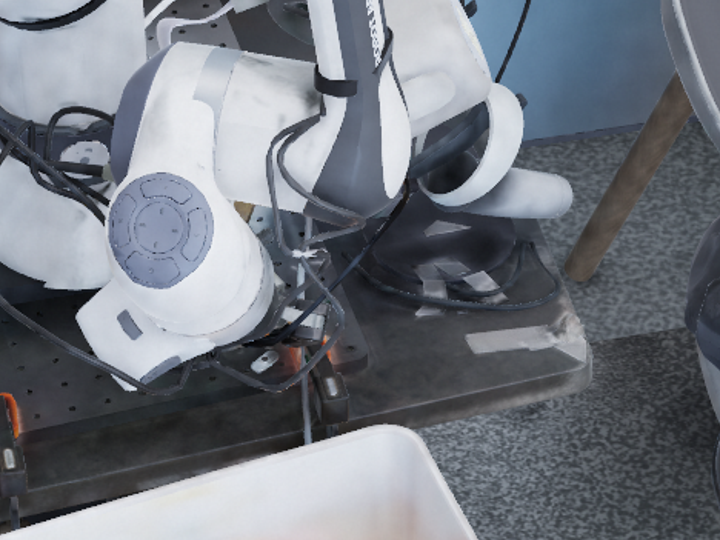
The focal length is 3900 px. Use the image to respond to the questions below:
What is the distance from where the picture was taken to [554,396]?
2.79 m

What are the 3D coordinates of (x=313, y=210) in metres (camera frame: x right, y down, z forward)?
(-0.030, -0.038, 2.480)

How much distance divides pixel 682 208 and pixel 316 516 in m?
1.46

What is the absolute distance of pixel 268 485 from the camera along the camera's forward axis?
2595mm

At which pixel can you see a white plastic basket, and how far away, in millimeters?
(388, 488), 2635 millimeters

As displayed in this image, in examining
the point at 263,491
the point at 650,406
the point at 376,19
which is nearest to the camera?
the point at 376,19

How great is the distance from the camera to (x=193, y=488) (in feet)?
8.44

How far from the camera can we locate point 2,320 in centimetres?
280.1

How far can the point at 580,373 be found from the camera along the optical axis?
277.7 centimetres

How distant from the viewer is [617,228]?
3.87 m

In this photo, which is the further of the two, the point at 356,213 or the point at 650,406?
the point at 650,406

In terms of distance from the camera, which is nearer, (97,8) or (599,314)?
(97,8)

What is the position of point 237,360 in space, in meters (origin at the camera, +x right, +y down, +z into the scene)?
(-0.087, 0.064, 2.767)

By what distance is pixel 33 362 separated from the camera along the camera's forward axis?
2.77 meters

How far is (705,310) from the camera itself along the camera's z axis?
7.502 feet

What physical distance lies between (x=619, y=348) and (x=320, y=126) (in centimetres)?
146.2

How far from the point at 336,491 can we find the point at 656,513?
1.13m

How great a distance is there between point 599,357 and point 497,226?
1003 mm
